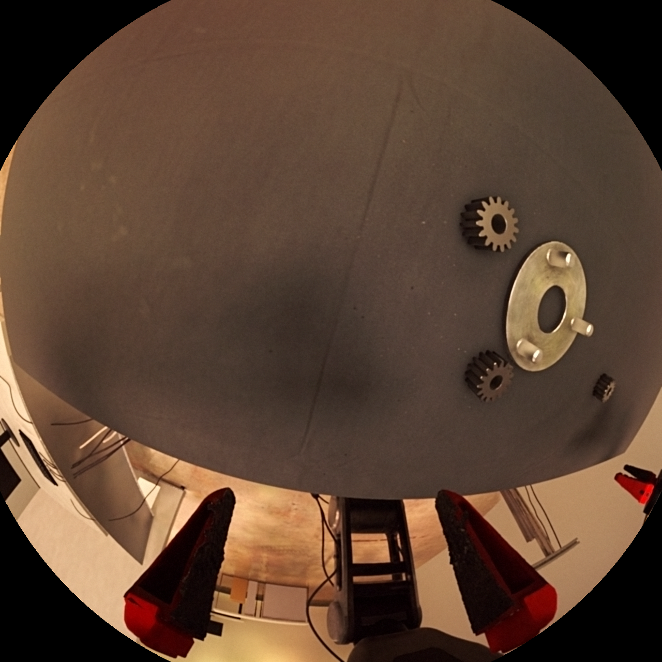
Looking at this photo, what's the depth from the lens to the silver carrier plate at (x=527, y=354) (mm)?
about 183 mm
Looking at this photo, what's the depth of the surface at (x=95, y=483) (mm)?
about 620 mm
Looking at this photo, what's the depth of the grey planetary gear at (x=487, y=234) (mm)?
about 146 mm
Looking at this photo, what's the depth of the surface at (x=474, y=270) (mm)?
about 180 mm
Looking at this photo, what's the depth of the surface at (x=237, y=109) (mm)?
about 131 mm
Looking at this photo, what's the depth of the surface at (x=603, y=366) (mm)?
about 229 mm
